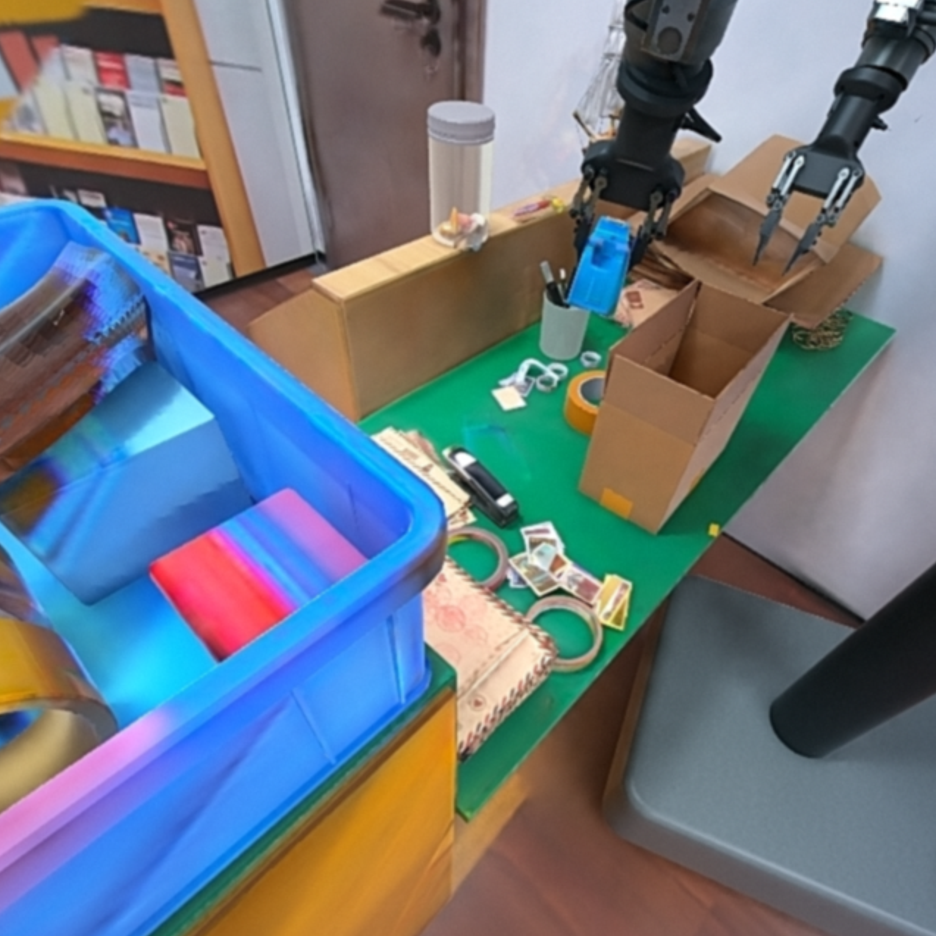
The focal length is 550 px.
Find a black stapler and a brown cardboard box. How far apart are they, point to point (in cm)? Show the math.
Black stapler: at (459, 462), depth ≈ 70.7 cm
Brown cardboard box: at (673, 385), depth ≈ 56.6 cm
Offset across the image ≈ 23.7 cm
Depth offset = 70.7 - 56.6 = 14.1 cm
Total distance = √(offset across the image² + depth offset²) = √(23.7² + 14.1²) = 27.6 cm
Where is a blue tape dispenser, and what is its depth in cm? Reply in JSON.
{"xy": [595, 269], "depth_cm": 55.3}
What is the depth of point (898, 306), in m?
1.08
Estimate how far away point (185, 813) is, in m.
0.18
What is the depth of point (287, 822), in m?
0.24
